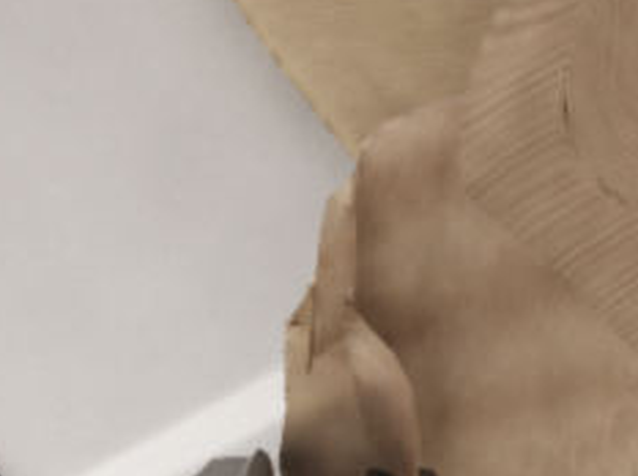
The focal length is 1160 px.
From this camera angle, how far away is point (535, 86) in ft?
0.333

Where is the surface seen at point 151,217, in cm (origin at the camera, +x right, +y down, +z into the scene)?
(-2.3, -0.3, 16.2)

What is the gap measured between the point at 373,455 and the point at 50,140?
0.279ft

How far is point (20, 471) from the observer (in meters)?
0.172

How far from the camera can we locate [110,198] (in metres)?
0.162

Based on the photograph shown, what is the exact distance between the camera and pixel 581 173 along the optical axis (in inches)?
4.21

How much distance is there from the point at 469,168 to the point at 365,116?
0.048 meters

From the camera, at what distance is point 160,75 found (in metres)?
0.157

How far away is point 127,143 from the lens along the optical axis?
0.524 feet

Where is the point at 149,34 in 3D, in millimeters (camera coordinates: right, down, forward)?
(-22, -27, 156)

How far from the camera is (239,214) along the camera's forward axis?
0.527 ft

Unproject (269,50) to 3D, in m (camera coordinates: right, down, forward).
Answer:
(-0.006, -0.024, 0.149)

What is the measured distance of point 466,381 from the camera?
0.358 ft

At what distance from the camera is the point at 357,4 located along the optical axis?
0.479 feet

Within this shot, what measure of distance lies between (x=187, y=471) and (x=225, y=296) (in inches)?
1.10
